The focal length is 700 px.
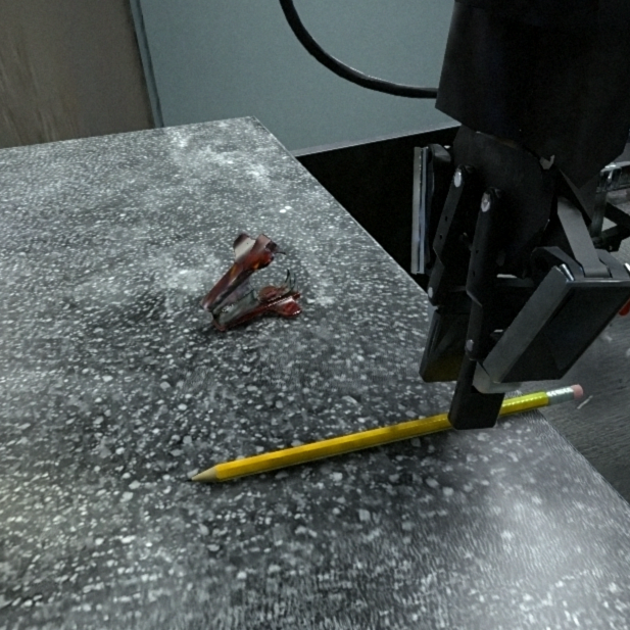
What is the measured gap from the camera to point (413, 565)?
261 millimetres

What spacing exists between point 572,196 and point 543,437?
129mm

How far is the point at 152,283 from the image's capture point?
469 mm

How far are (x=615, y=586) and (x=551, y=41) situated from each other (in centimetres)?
19.1

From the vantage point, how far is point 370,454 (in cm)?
31.5

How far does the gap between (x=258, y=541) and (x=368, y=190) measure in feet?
2.003

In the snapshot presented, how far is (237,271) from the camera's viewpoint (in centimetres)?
40.6

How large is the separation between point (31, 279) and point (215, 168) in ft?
0.704

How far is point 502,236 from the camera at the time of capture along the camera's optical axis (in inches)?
10.10

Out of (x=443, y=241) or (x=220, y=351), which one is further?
(x=220, y=351)

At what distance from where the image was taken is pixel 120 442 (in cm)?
33.7

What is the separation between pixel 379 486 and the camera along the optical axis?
0.977ft

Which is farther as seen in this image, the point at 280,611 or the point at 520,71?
the point at 280,611

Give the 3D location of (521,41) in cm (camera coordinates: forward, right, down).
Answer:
(21.9, 6.5, -8.6)

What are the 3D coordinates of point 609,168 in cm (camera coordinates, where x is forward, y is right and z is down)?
(75.0, 32.6, -16.2)

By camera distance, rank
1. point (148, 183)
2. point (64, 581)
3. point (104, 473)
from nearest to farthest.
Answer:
point (64, 581)
point (104, 473)
point (148, 183)

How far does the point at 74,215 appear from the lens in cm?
57.1
